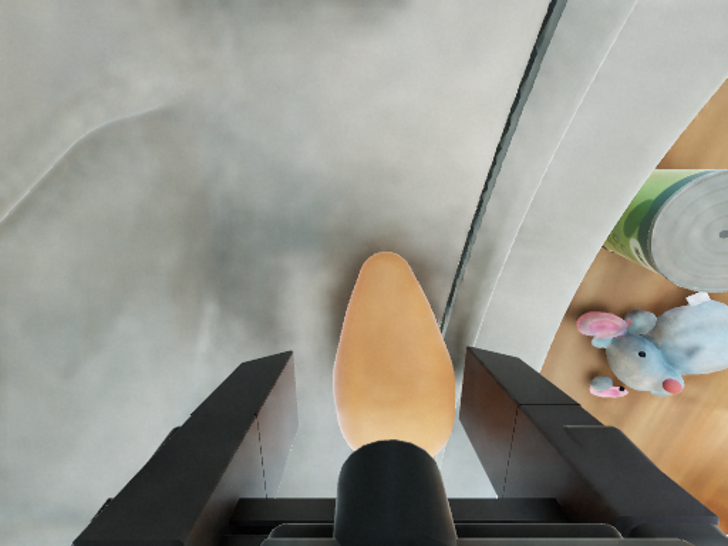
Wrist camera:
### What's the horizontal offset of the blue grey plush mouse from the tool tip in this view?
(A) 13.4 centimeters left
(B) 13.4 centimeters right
(B)

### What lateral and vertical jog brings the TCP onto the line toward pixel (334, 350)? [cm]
1.5 centimeters left and 0.1 centimeters up.

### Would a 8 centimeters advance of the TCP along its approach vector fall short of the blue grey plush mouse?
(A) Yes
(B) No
(B)

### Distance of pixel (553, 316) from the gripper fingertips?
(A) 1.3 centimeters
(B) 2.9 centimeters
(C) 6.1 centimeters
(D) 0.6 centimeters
(C)

